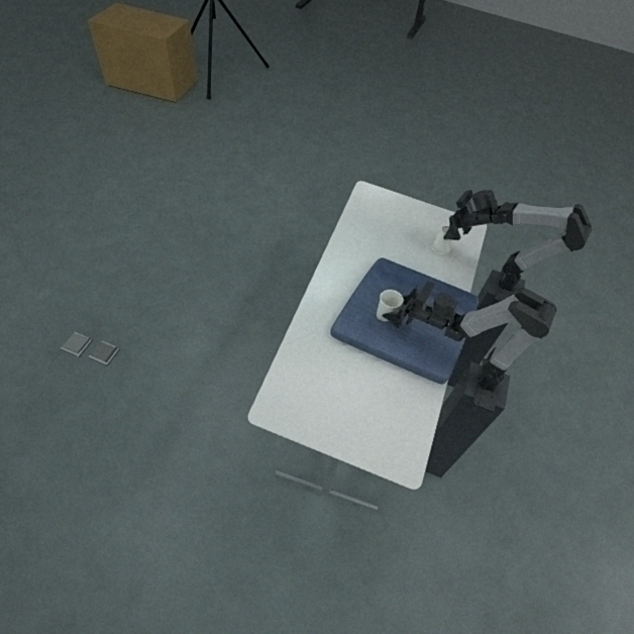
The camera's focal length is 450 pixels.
Operator: How much distance separates the camera from pixel (282,456) in metres? Round it.
Robot: It's roughly 2.0m from the lens.
Operator: Please tell me the depth of pixel (633,529) as seen from the camera. Report lengths in metres. Round it.
Robot: Looks like 2.0m.
Operator: Give the depth of pixel (56,371) relative to the camera. Report lengths in metres. Round it.
Robot: Looks like 2.2m.
